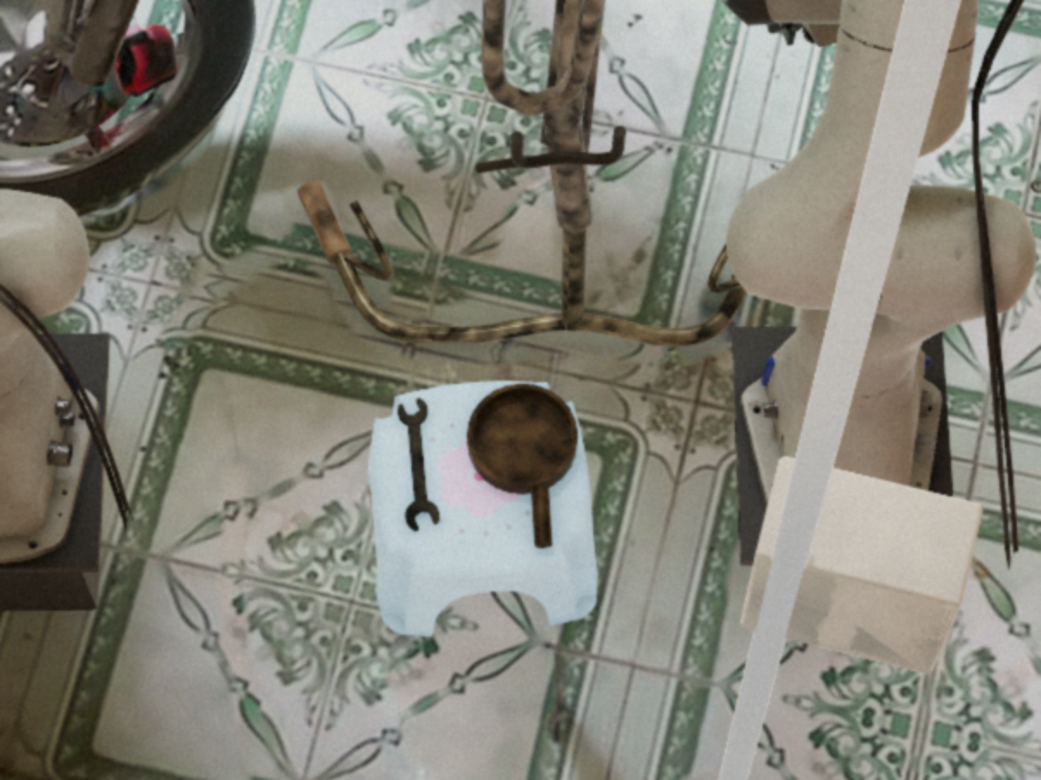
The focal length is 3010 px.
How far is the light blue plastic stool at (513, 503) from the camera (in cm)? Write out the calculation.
Physical size ~ 21.5 cm
Endpoints: (373, 515), (590, 497)
Apparent size = sqrt((590 - 373)**2 + (515 - 497)**2) = 218 px
Distance = focal length * physical size / apparent size = 3010 * 21.5 / 218 = 296.9 cm
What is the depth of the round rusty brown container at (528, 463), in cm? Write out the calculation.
Physical size ~ 9.8 cm
Endpoints: (469, 448), (565, 473)
Apparent size = sqrt((565 - 469)**2 + (473 - 448)**2) = 99 px
Distance = focal length * physical size / apparent size = 3010 * 9.8 / 99 = 298.0 cm
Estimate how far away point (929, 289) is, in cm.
247.1
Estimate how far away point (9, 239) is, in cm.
246.1
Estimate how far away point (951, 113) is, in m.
2.413
